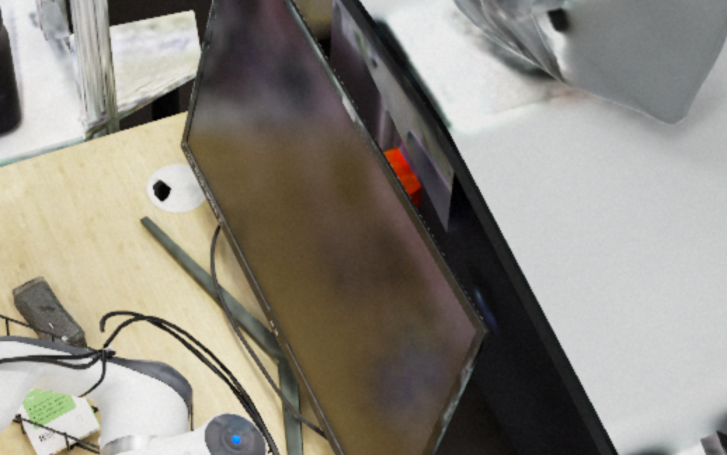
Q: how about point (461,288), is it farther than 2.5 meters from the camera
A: nope
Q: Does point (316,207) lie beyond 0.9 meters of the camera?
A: yep
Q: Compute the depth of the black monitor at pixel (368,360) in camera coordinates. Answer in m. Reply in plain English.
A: Measured from the camera, the black monitor at pixel (368,360) is 2.07 meters away.
